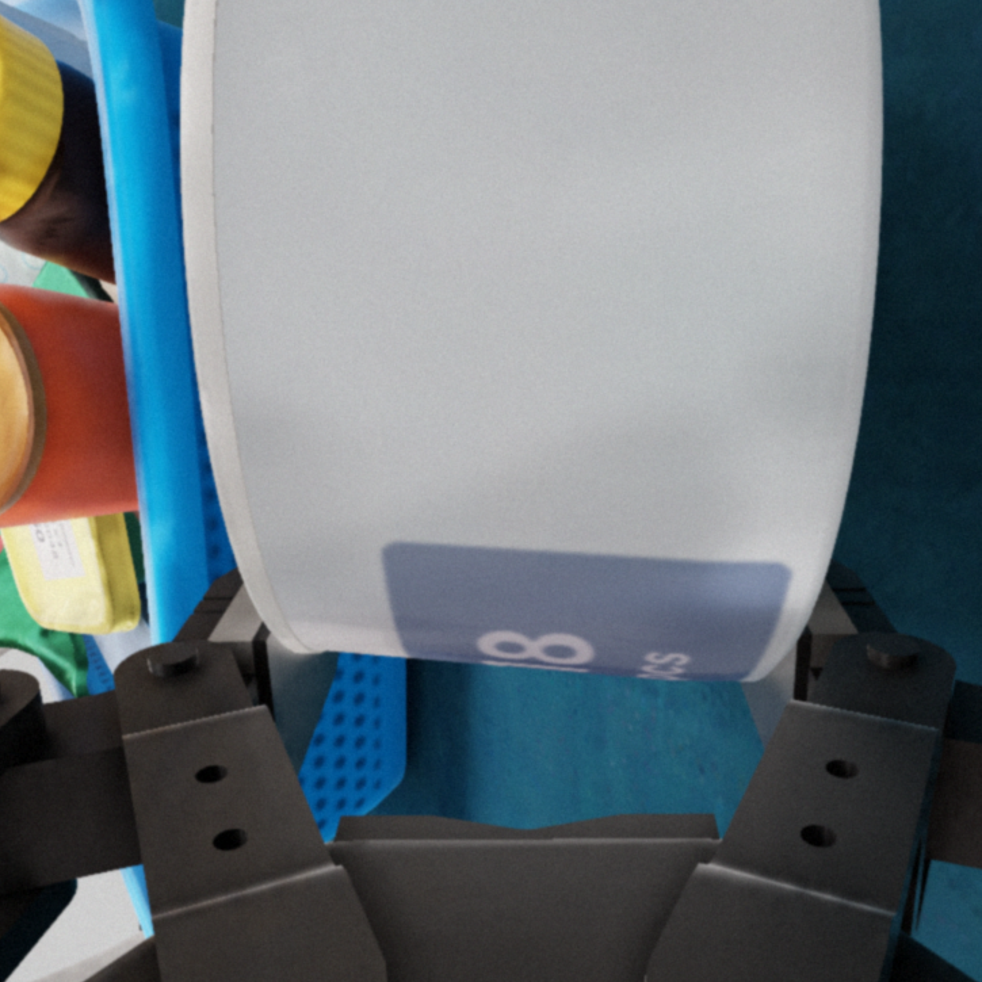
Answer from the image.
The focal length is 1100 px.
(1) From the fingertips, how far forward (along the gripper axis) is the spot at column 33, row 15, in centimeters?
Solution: approximately 16.8 centimeters
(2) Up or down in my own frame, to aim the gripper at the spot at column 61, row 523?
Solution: down
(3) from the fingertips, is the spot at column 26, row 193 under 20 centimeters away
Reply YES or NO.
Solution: YES
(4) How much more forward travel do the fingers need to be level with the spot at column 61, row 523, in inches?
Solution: approximately 6.8 inches
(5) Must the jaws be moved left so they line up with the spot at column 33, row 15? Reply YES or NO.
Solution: YES
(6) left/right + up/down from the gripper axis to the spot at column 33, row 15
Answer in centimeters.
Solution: left: 13.2 centimeters / up: 8.8 centimeters
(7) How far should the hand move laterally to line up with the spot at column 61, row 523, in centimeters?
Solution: left: 14.7 centimeters
